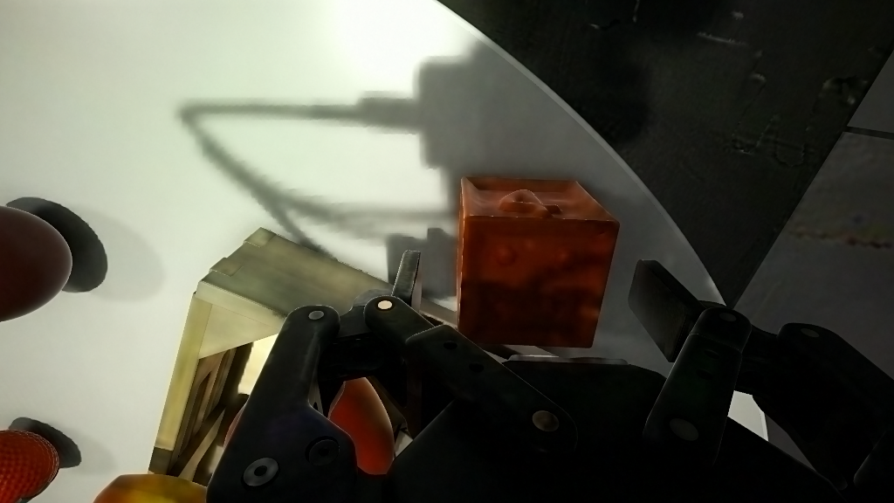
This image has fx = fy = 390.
Question: how far in front of the tool tip is point <170, 79>, along the approach
Answer: ~1.0 in

Question: What's the approach-axis offset to point <437, 262> from the fingertips?
Answer: ~1.0 in

Question: What side-to-side motion aligns the claw with point <437, 262>?
Answer: left: 1.5 in

